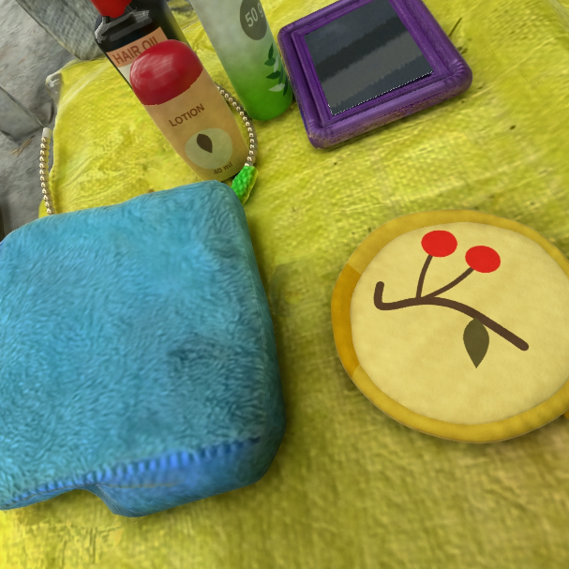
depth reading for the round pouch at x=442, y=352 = 15 centimetres
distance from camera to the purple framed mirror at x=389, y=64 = 23 centimetres
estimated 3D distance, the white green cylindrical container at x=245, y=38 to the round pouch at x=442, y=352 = 18 centimetres
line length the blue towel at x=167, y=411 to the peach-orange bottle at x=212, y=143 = 14 centimetres
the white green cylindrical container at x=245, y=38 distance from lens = 21 centimetres
